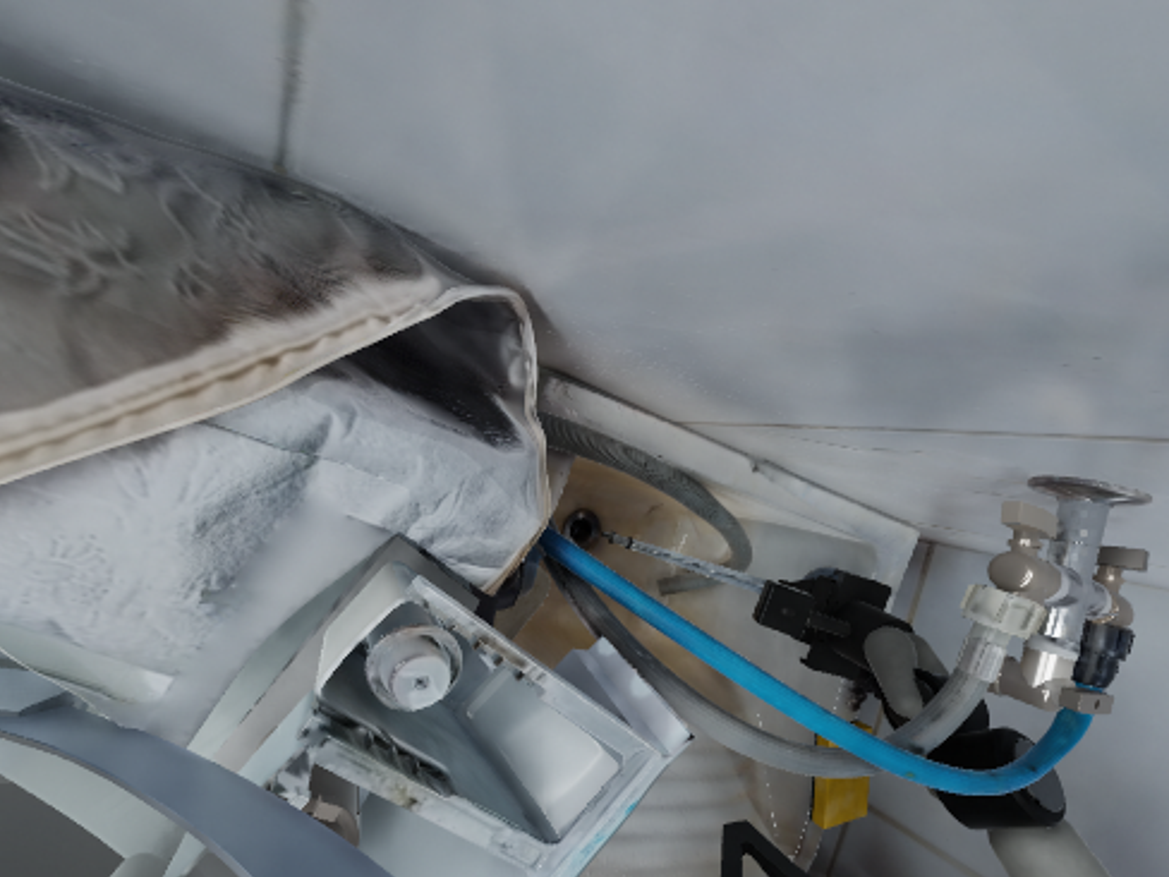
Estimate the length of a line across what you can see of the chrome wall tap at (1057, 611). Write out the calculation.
Real size ≈ 13.6 cm
Edges: (1041, 709), (1080, 476)
Size in the image = sqrt((1080 - 1041)^2 + (709 - 476)^2) = 236 px
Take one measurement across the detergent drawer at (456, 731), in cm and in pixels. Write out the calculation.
Real size ≈ 14.4 cm
Edges: (326, 633), (606, 845)
Size in the image = sqrt((606 - 326)^2 + (845 - 633)^2) = 351 px
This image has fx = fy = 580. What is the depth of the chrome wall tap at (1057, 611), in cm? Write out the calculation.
Distance from the camera = focal length * real size / size in the image = 580 * 13.6 / 236 = 33.4 cm
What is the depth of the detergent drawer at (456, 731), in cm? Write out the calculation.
Distance from the camera = focal length * real size / size in the image = 580 * 14.4 / 351 = 23.8 cm
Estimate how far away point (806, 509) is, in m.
0.619
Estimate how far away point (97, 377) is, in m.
0.174
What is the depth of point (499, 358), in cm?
33.3
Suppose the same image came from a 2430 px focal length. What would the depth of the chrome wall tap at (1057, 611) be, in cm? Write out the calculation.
Distance from the camera = focal length * real size / size in the image = 2430 * 13.6 / 236 = 140.0 cm
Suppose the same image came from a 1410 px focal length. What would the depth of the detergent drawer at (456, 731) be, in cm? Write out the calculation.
Distance from the camera = focal length * real size / size in the image = 1410 * 14.4 / 351 = 57.8 cm
